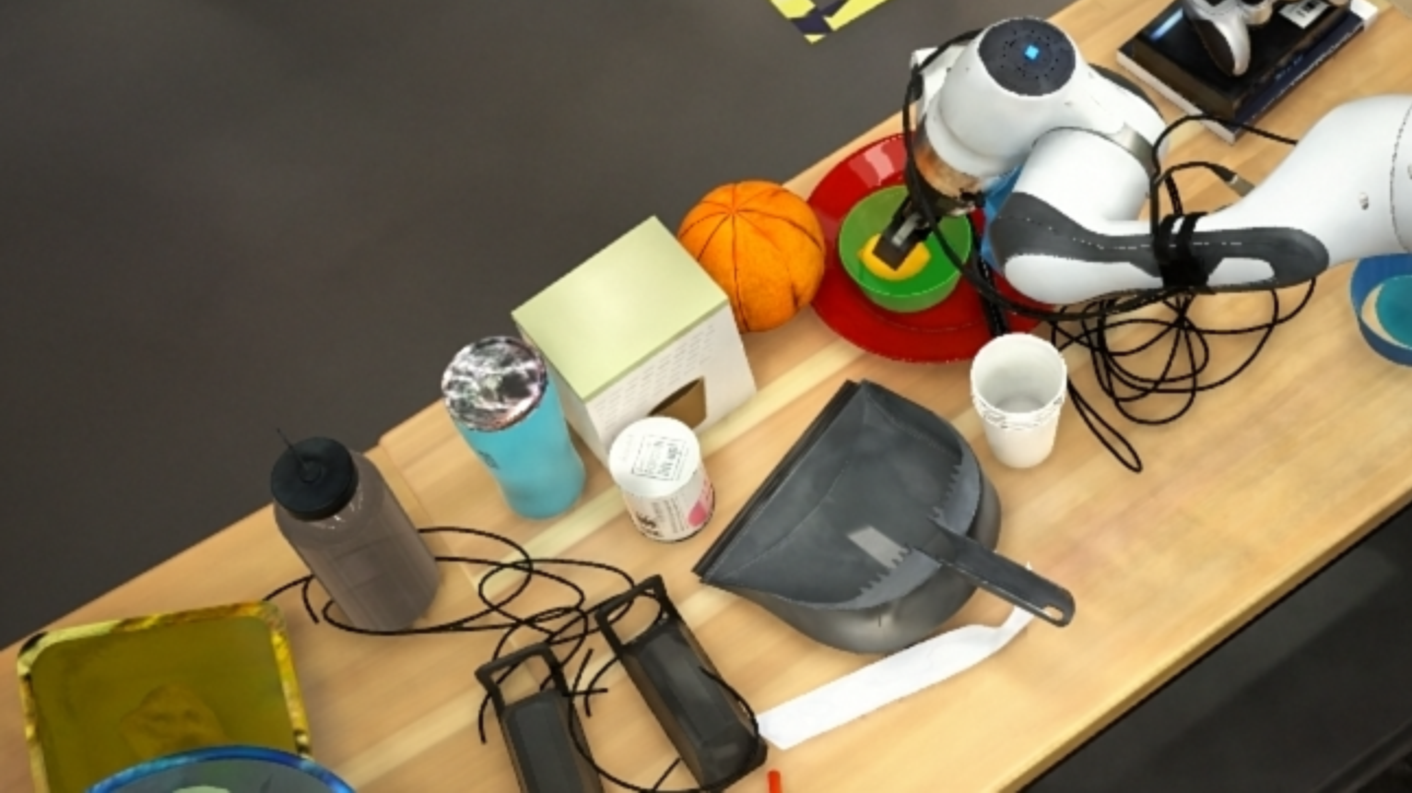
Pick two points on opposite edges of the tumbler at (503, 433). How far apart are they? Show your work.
True size ≈ 8.1 cm
Opposite edges: (472, 450), (561, 405)
Apparent size = √((561 − 472)² + (450 − 405)²) = 100 px
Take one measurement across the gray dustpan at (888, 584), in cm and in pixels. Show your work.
True size ≈ 18.9 cm
Opposite edges: (837, 648), (983, 469)
Apparent size = √((983 − 837)² + (648 − 469)²) = 231 px
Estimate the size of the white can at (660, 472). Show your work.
True size ≈ 11.4 cm
Opposite edges: (637, 421), (689, 537)
Apparent size = √((689 − 637)² + (537 − 421)²) = 127 px
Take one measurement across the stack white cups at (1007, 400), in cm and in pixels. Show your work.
True size ≈ 7.5 cm
Opposite edges: (973, 400), (1064, 400)
Apparent size = 1064 − 973 = 91 px
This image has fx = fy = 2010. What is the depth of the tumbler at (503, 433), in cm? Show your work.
Distance from the camera = focal length × true size ÷ apparent size = 2010 × 8.1 ÷ 100 = 162.8 cm
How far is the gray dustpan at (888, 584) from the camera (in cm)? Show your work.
Distance from the camera = focal length × true size ÷ apparent size = 2010 × 18.9 ÷ 231 = 164.5 cm
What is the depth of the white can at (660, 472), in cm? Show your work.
Distance from the camera = focal length × true size ÷ apparent size = 2010 × 11.4 ÷ 127 = 180.4 cm
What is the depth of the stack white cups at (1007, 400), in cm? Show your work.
Distance from the camera = focal length × true size ÷ apparent size = 2010 × 7.5 ÷ 91 = 165.7 cm
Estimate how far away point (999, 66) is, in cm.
147.2
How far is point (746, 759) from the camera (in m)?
1.592
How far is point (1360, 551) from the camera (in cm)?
270.1
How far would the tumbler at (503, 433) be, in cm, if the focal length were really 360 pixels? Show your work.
Distance from the camera = focal length × true size ÷ apparent size = 360 × 8.1 ÷ 100 = 29.2 cm
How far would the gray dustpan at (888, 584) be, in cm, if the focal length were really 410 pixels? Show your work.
Distance from the camera = focal length × true size ÷ apparent size = 410 × 18.9 ÷ 231 = 33.5 cm
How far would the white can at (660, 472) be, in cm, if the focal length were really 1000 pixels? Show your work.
Distance from the camera = focal length × true size ÷ apparent size = 1000 × 11.4 ÷ 127 = 89.8 cm
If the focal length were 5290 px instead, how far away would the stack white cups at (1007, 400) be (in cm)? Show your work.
Distance from the camera = focal length × true size ÷ apparent size = 5290 × 7.5 ÷ 91 = 436.0 cm
